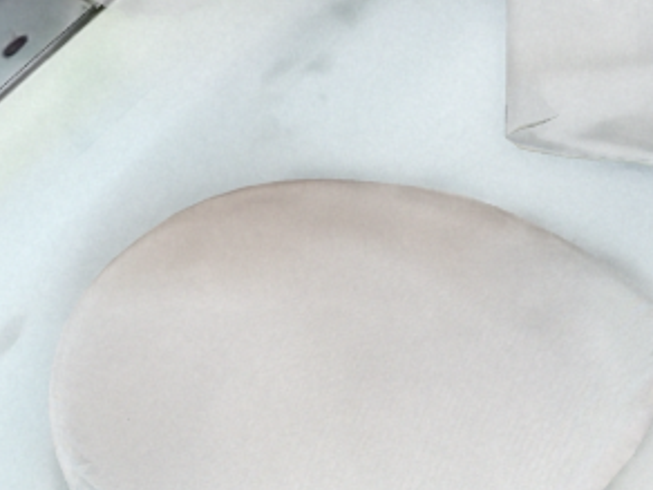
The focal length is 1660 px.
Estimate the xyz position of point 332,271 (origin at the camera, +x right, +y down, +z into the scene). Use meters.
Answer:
(0.002, 0.009, 0.530)

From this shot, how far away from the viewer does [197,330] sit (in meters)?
0.52

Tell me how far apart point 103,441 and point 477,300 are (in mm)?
125

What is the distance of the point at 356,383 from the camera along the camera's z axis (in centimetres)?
51.2

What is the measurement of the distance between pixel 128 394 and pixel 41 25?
189 mm

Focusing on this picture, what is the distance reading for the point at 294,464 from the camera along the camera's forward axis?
1.637 ft

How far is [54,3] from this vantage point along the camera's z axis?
642mm

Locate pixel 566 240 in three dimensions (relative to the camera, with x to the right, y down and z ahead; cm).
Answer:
(7.9, -0.1, 55.0)

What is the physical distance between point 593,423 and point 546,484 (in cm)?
2.5

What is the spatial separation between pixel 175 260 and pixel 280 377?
0.195 ft

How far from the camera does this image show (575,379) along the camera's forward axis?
20.49 inches

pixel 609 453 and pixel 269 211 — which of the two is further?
pixel 269 211

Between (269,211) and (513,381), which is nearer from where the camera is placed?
(513,381)

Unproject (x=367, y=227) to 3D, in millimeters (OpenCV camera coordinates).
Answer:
(14, -6, 545)

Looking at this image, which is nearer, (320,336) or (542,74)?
(320,336)

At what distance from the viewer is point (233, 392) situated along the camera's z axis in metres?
0.51

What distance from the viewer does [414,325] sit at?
0.52m

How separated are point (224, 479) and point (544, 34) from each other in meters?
0.20

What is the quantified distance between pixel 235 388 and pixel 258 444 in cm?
1.9

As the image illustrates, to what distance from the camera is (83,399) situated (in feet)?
1.68

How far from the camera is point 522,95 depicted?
1.892 ft
